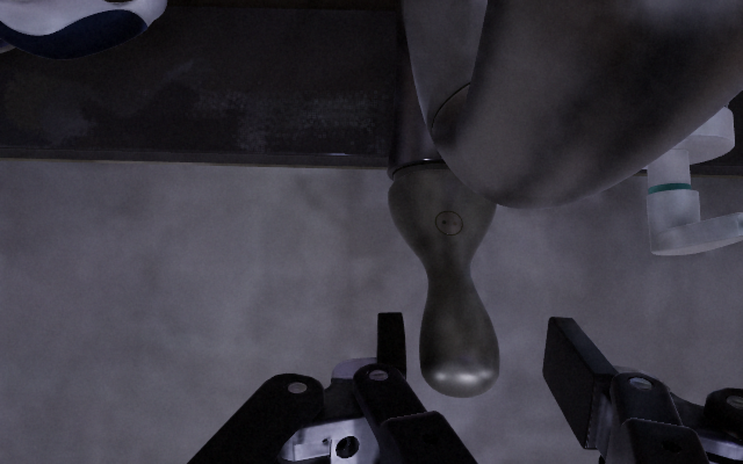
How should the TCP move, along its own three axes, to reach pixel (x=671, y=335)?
Go 15.3 cm to the right, 6.8 cm down and 14.5 cm forward.
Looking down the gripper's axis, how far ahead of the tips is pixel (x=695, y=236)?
It's 7.3 cm.
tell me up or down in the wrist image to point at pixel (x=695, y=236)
Up, in the image.
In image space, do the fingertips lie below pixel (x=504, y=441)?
No.
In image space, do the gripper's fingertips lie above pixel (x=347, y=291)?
No.
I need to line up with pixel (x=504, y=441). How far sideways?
Around 4.6 cm to the right.
